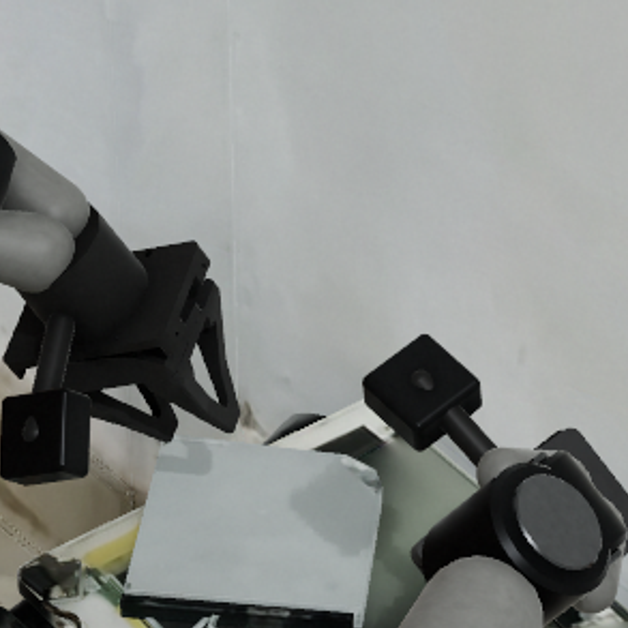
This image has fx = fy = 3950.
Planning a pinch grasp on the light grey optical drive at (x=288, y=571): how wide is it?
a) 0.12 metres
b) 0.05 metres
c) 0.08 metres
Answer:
a) 0.12 metres
